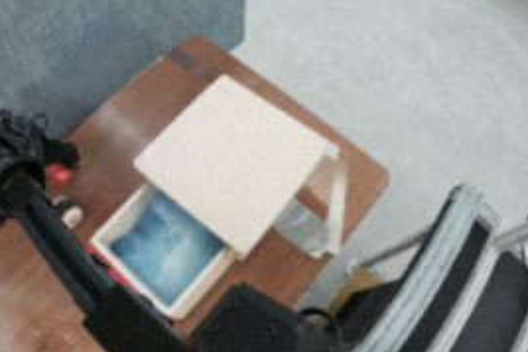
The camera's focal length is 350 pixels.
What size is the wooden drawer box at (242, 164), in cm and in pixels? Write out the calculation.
Real span ≈ 15.6 cm
Opposite edges: (181, 112), (287, 204)
Span in the image = √((287 - 181)² + (204 - 112)²) = 140 px
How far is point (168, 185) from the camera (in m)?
0.349
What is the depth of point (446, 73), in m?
1.459
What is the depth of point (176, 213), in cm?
39.9
